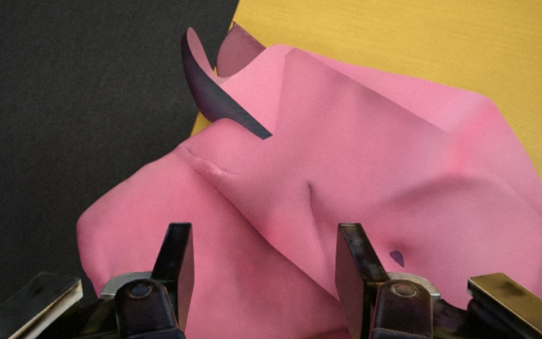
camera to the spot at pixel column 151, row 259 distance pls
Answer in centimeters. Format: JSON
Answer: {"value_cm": 26.4}
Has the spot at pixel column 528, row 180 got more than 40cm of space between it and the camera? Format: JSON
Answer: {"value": false}
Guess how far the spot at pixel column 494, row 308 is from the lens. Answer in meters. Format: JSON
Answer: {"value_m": 0.113}
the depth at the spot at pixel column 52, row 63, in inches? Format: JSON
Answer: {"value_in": 47.7}
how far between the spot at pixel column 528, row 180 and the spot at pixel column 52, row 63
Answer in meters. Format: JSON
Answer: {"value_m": 1.188}
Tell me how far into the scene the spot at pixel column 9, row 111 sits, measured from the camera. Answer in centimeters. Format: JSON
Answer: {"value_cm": 115.8}
